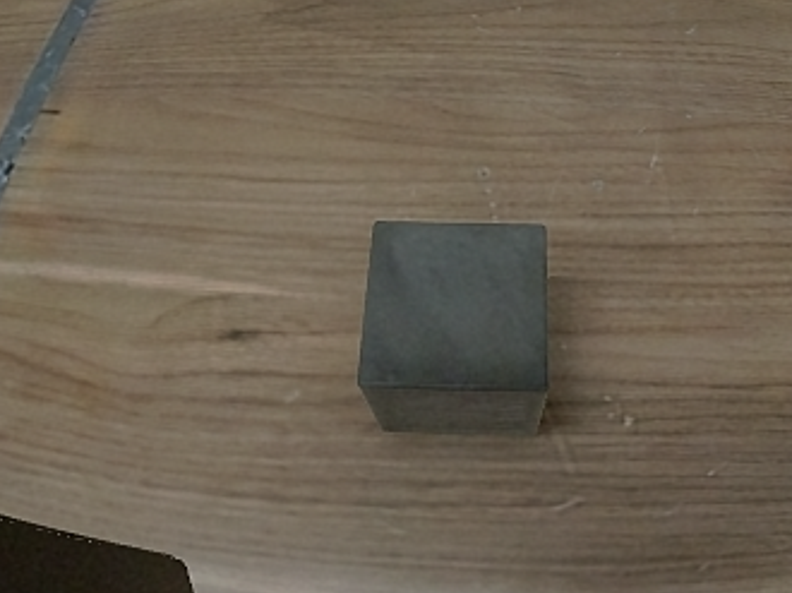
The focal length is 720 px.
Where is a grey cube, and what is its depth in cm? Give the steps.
Position in the image: (442, 303)
Edge pixels: (362, 327), (547, 327)
Span in the image = 547 − 362 = 185 px
Physical span ≈ 5.1 cm
Distance from the camera = focal length × physical span ÷ span in the image = 720 × 5.1 ÷ 185 = 19.8 cm
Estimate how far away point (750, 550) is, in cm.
21.3
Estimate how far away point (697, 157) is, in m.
0.292
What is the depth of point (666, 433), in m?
0.234
